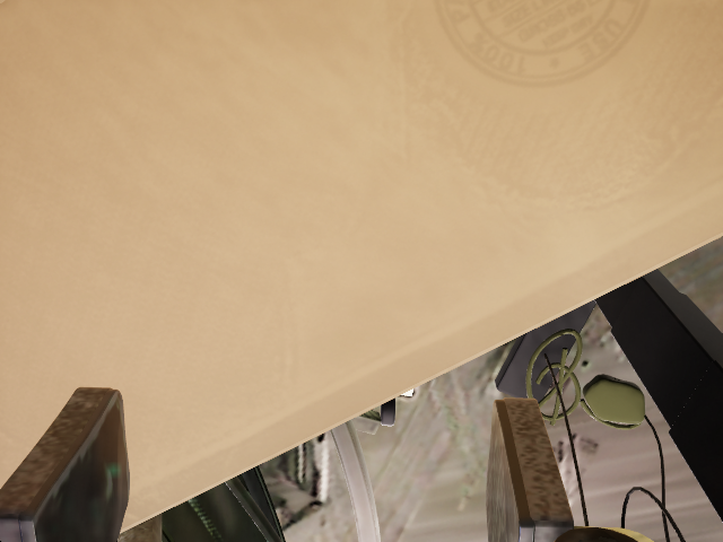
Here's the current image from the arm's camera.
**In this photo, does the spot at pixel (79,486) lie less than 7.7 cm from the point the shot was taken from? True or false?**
false

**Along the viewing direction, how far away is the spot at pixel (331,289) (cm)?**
around 22.5 cm

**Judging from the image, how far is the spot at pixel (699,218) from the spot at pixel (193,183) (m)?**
around 0.131 m

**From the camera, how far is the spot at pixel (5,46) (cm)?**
around 20.6 cm

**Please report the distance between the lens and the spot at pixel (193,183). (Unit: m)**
around 0.216 m

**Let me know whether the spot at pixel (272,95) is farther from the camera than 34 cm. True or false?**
false

